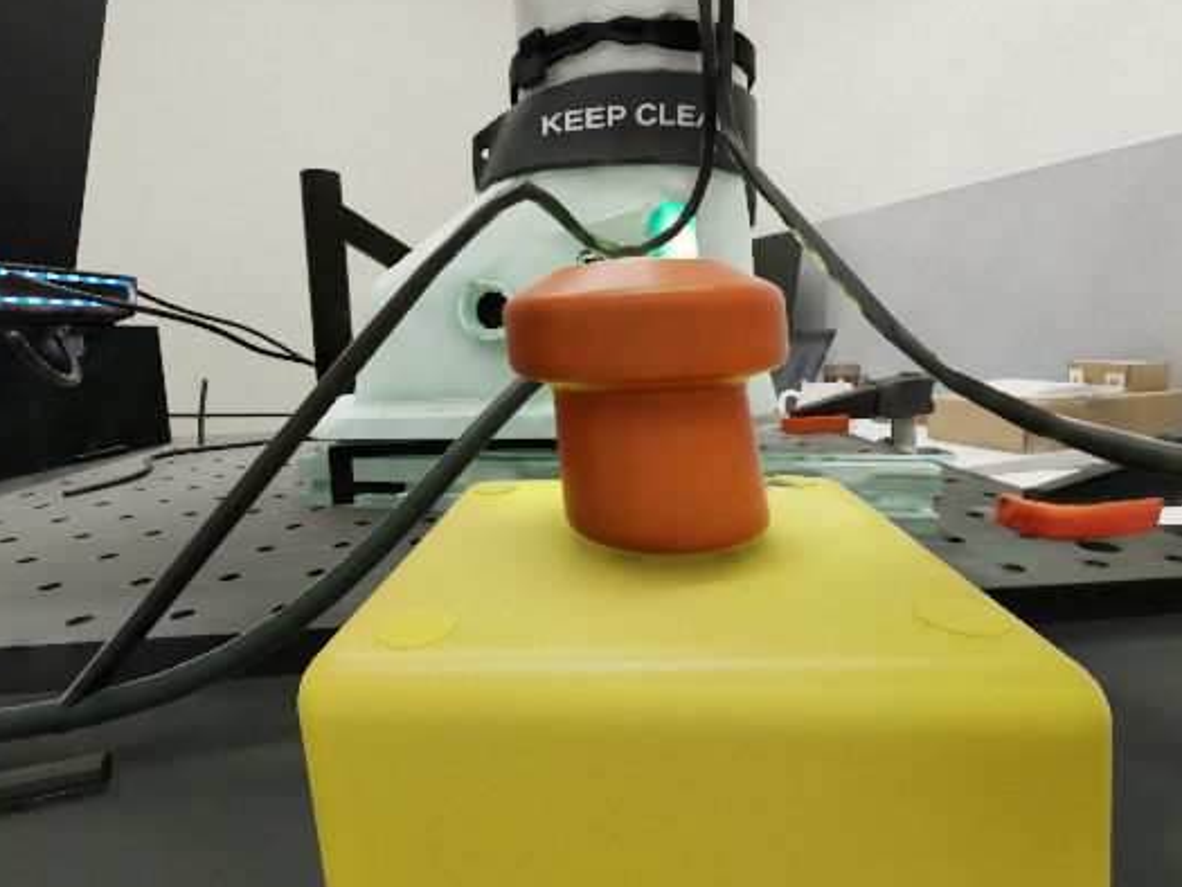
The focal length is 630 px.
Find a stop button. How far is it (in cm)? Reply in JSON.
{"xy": [505, 735], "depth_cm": 5.4}
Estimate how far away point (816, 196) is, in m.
2.076
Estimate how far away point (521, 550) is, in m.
0.084
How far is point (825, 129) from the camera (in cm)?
201.7
